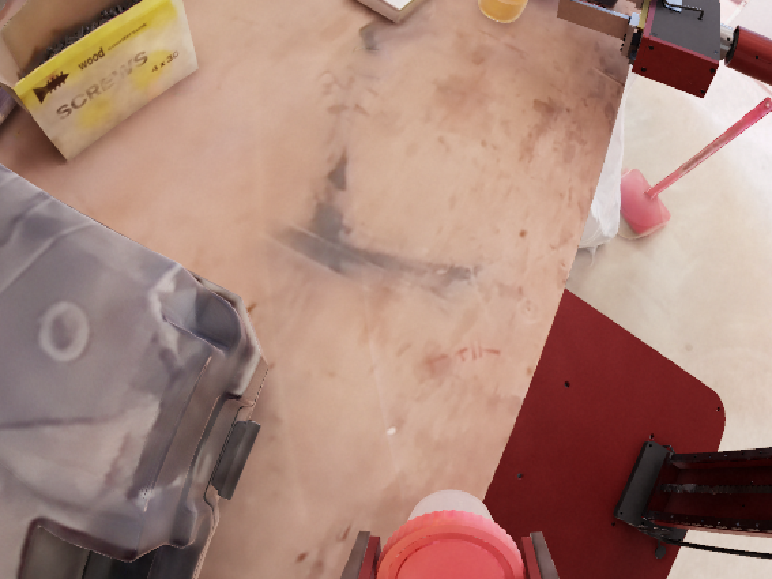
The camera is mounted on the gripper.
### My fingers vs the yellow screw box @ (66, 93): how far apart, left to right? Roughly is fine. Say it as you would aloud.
Left: twenty-eight centimetres

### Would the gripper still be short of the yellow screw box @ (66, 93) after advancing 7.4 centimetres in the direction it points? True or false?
True

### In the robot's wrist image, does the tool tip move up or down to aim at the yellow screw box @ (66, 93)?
Up

